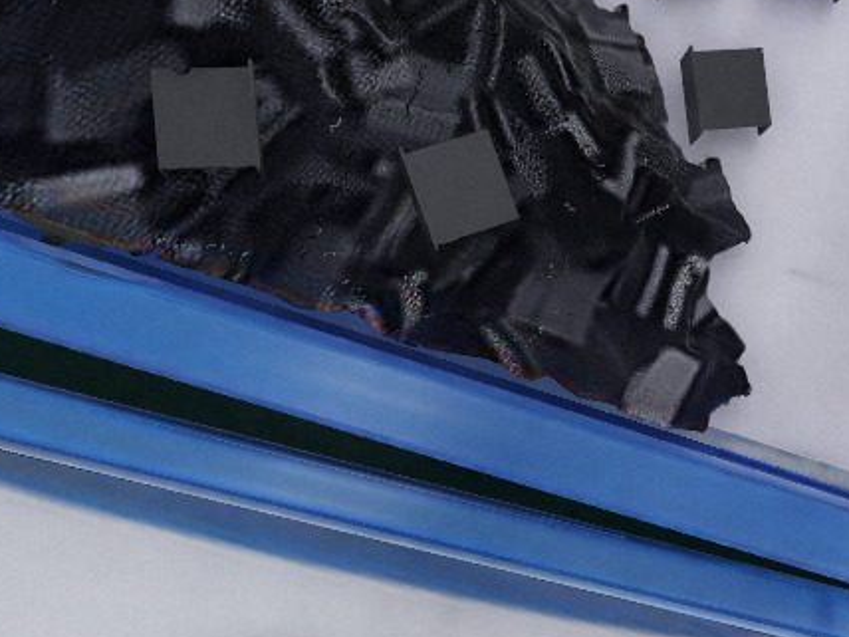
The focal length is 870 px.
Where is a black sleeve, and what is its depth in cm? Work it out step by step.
Position in the image: (730, 102)
Endpoints: (684, 95), (767, 86)
Size in the image = √((767 − 684)² + (95 − 86)²) = 83 px
Real size ≈ 2.2 cm
Distance = focal length × real size ÷ size in the image = 870 × 2.2 ÷ 83 = 23.1 cm
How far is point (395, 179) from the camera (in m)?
0.20
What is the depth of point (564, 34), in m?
0.21
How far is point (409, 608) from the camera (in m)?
0.22
